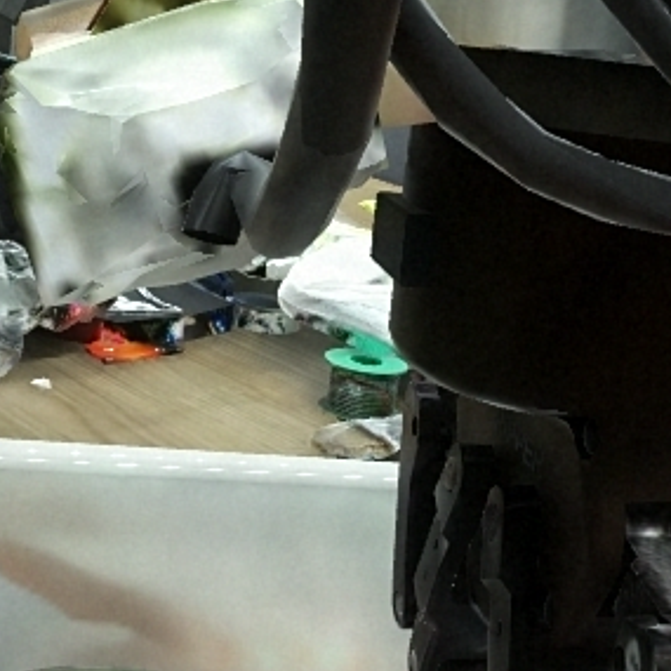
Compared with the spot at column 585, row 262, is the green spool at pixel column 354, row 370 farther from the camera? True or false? True
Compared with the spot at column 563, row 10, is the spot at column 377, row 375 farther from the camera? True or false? True
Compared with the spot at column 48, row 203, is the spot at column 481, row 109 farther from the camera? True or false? False
